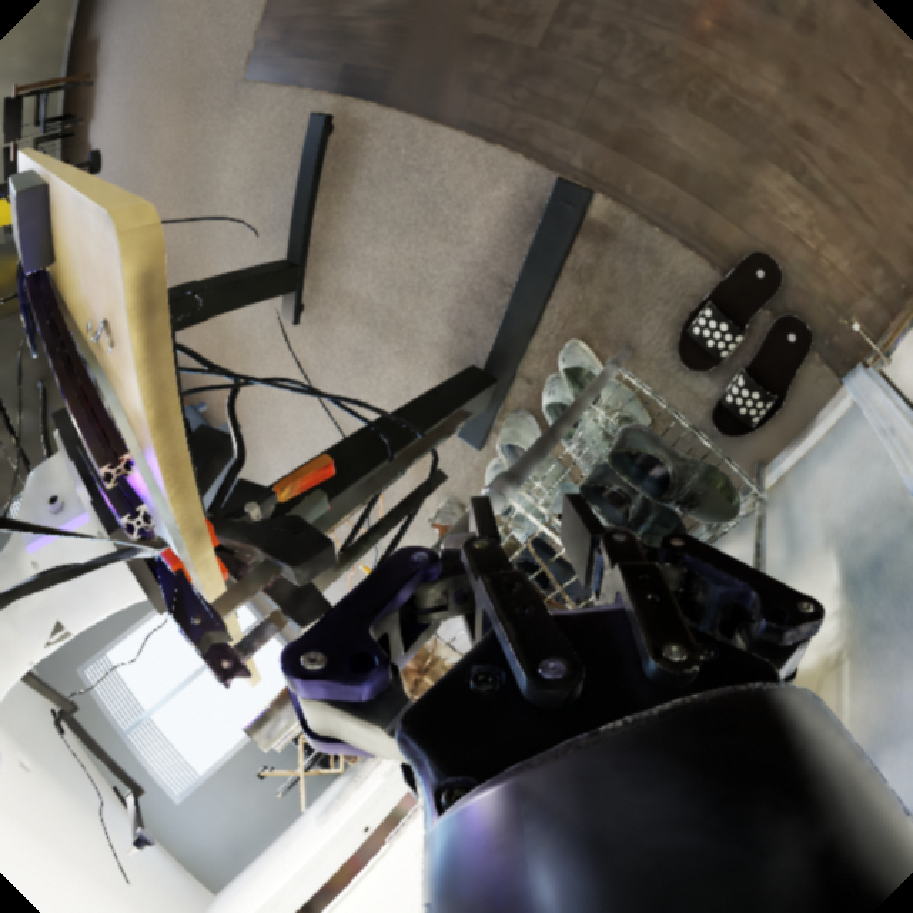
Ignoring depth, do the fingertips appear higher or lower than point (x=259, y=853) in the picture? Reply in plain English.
In the picture, the fingertips appear higher than point (x=259, y=853).
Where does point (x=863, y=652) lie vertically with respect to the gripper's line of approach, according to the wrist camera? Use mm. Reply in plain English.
187 mm down.
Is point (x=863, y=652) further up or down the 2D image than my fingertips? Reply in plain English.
In the 2D image, point (x=863, y=652) appears further down.
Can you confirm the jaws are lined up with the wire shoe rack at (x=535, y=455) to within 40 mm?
no
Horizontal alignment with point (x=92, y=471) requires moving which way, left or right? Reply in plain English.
That's left.
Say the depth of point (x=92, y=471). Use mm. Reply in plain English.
The camera is 284 mm from point (x=92, y=471).
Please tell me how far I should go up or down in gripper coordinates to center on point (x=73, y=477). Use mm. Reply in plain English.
The up/down offset of point (x=73, y=477) from the tool axis, in gripper coordinates, is 26 mm down.
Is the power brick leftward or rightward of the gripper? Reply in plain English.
left
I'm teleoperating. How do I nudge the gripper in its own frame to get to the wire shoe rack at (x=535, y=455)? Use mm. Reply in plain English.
You'd move 68 mm right, 59 mm down and 283 mm forward.
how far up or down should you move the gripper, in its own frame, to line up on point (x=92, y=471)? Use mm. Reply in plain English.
The up/down move of the end effector in its own frame that lines it up with point (x=92, y=471) is 20 mm down.
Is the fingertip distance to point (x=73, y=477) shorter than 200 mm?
no
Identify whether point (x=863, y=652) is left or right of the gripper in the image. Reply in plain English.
Point (x=863, y=652)? right.
